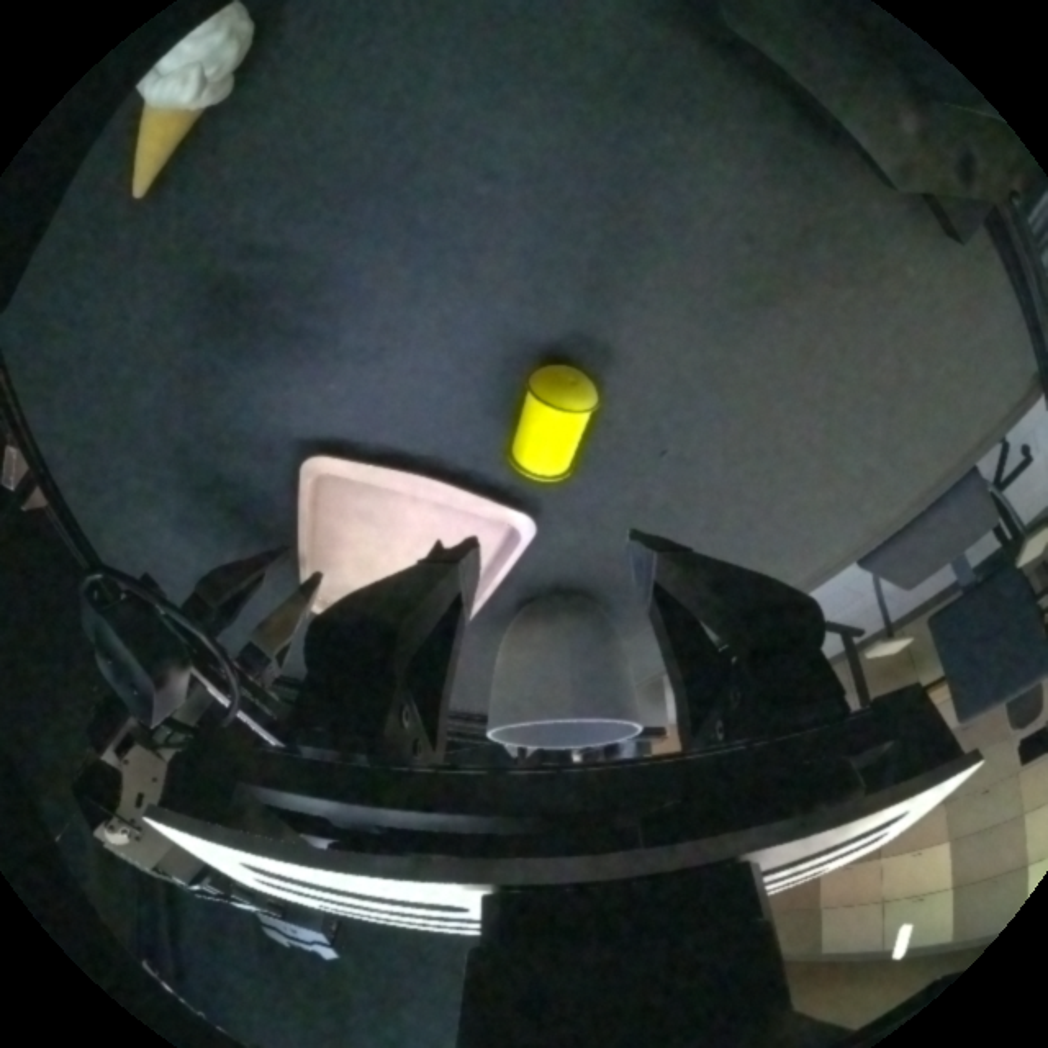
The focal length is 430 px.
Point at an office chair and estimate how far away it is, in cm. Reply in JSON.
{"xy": [976, 642], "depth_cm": 81.2}
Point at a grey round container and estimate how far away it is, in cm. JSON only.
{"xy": [541, 704], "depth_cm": 27.7}
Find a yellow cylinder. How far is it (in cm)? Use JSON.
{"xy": [562, 405], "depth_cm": 17.0}
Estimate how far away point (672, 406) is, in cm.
20.6
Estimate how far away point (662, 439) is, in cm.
22.4
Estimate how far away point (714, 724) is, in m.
0.09
